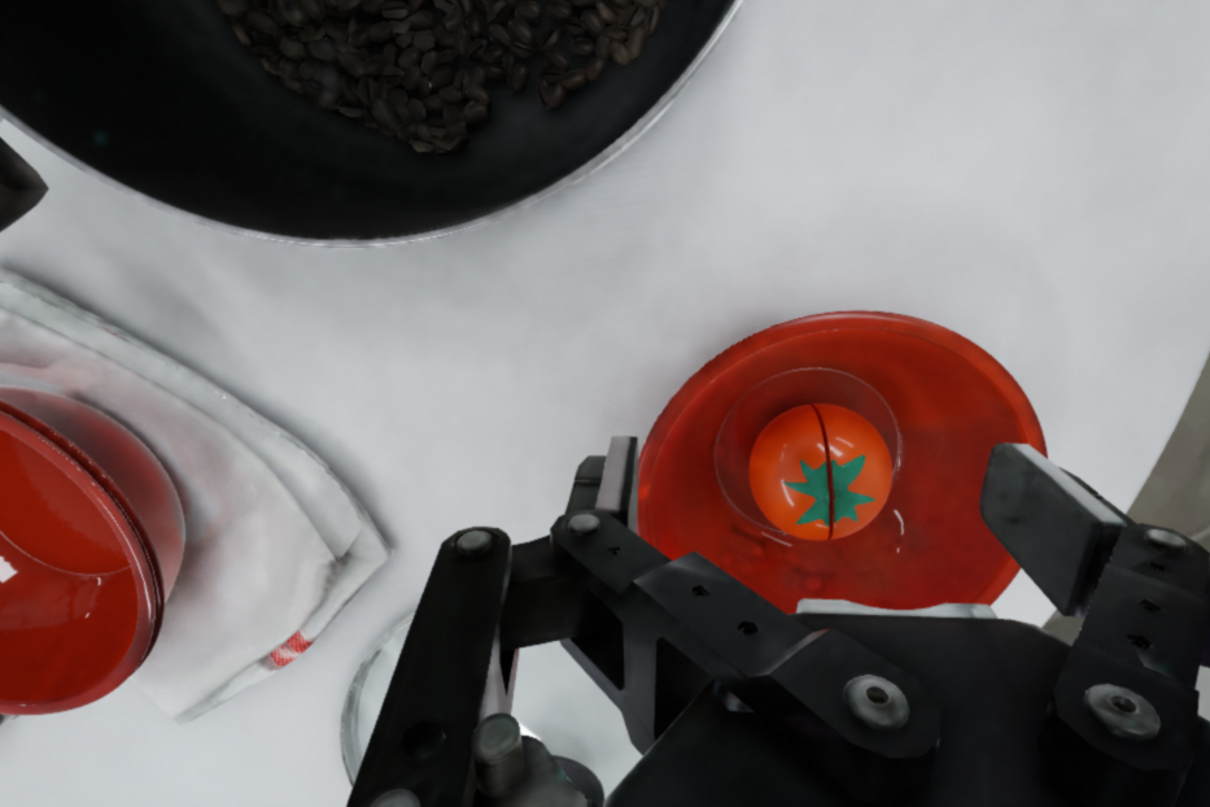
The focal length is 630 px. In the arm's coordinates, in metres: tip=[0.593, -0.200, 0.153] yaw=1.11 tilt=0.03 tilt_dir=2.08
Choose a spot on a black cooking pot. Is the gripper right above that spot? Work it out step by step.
Black cooking pot: at (153, 73)
Going straight down, the gripper lands at: (751, 355)
Offset right in the image ≈ -0.214 m
Offset up in the image ≈ 0.101 m
Image right, in the arm's axes = (cos(yaw), sin(yaw)) = (cos(1.11), sin(1.11)) = (0.445, 0.896)
Image up, in the arm's axes = (-sin(yaw), cos(yaw)) = (-0.896, 0.445)
Move = offset right × image right + offset up × image up = -0.214 × (0.445, 0.896) + 0.101 × (-0.896, 0.445) = (-0.186, -0.147) m
Goal = tip + move = (0.593, -0.200) + (-0.186, -0.147) = (0.407, -0.347) m
Length of the move = √((-0.186)² + (-0.147)²) = 0.237 m
Lined up (within 0.02 m)? 0.237 ≥ 0.02, so no
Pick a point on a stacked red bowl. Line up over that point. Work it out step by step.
Stacked red bowl: at (145, 492)
Going straight down, the gripper lands at: (751, 355)
Offset right in the image ≈ -0.259 m
Offset up in the image ≈ -0.063 m
Image right, in the arm's axes = (cos(yaw), sin(yaw)) = (cos(1.11), sin(1.11)) = (0.445, 0.896)
Image up, in the arm's axes = (-sin(yaw), cos(yaw)) = (-0.896, 0.445)
Move = offset right × image right + offset up × image up = -0.259 × (0.445, 0.896) + (-0.063) × (-0.896, 0.445) = (-0.059, -0.260) m
Goal = tip + move = (0.593, -0.200) + (-0.059, -0.260) = (0.534, -0.460) m
Length of the move = √((-0.059)² + (-0.260)²) = 0.267 m
Lined up to begin with (within 0.02 m)? 0.267 ≥ 0.02, so no
